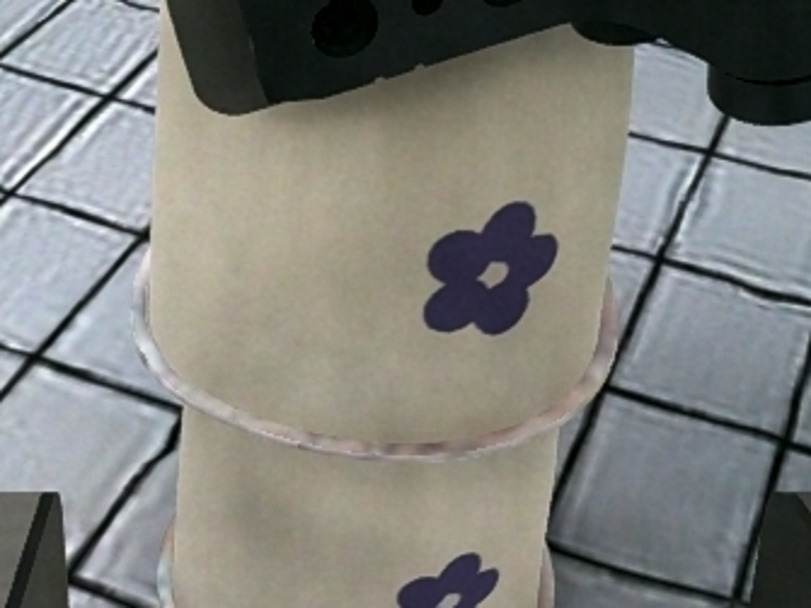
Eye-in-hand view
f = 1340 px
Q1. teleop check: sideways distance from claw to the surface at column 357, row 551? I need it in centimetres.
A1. Left: 0.5 centimetres.

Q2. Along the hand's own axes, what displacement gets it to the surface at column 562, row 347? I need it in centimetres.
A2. Right: 2.2 centimetres, then up: 1.8 centimetres, then forward: 1.7 centimetres.

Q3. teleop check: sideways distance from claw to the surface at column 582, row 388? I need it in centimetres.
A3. Right: 2.6 centimetres.

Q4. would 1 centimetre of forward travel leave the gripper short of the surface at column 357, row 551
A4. Yes.

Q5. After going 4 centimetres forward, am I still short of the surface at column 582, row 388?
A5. No.

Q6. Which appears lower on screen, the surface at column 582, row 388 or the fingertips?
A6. The fingertips.

